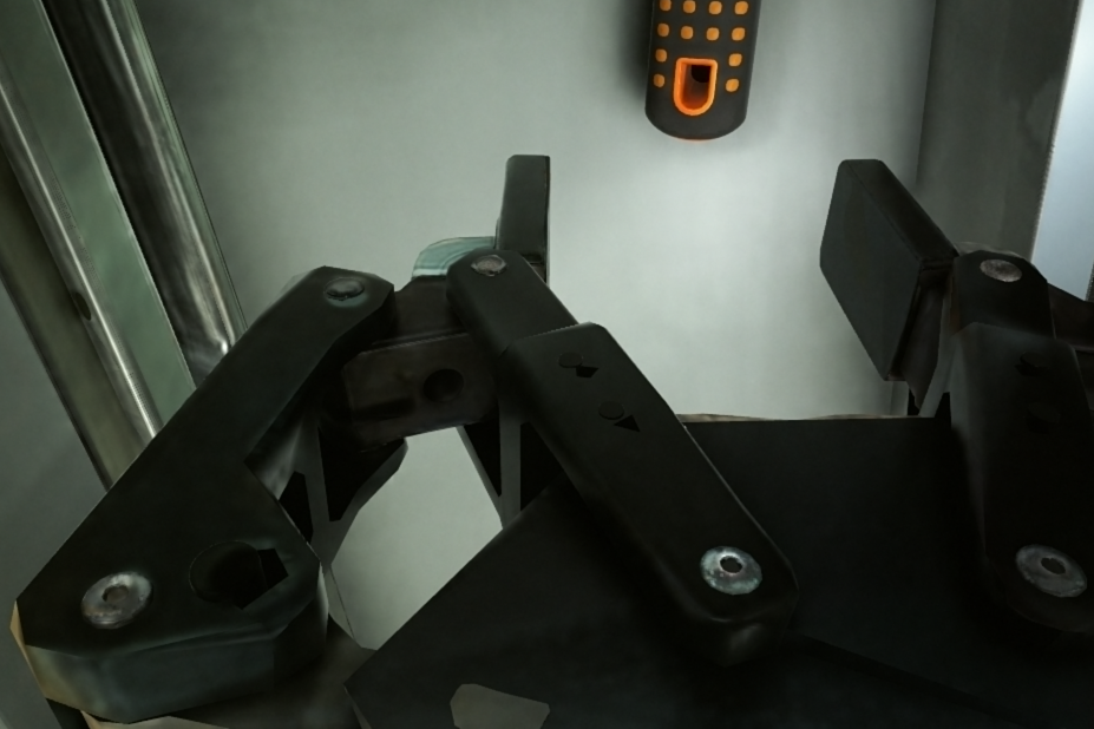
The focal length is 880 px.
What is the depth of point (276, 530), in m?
0.078
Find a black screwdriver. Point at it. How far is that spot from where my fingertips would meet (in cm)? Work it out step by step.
Where the fingertips would meet: at (686, 204), depth: about 16.2 cm
Black screwdriver: at (731, 7), depth: about 22.0 cm
Ahead = object depth - fingertip depth = 22.0 - 16.2 = 5.8 cm
Right of the fingertips: about 2.0 cm
Down from the fingertips: about -5.9 cm
Straight-line distance = sqrt(ahead^2 + right^2 + down^2) = sqrt(5.8^2 + 2.0^2 + (-5.9)^2) = 8.5 cm
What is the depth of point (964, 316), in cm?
10.8
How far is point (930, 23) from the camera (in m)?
0.251
